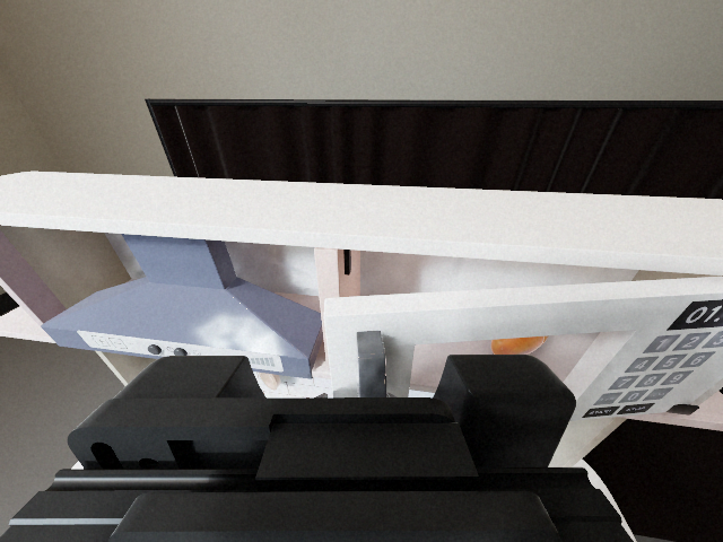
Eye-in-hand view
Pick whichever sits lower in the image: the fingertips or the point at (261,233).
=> the fingertips
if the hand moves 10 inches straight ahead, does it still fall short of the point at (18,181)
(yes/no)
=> no
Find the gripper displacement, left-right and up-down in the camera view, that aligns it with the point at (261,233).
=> left: 2.4 inches / up: 3.5 inches
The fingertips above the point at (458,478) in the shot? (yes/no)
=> yes
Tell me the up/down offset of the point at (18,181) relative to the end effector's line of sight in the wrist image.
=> up: 4.5 inches
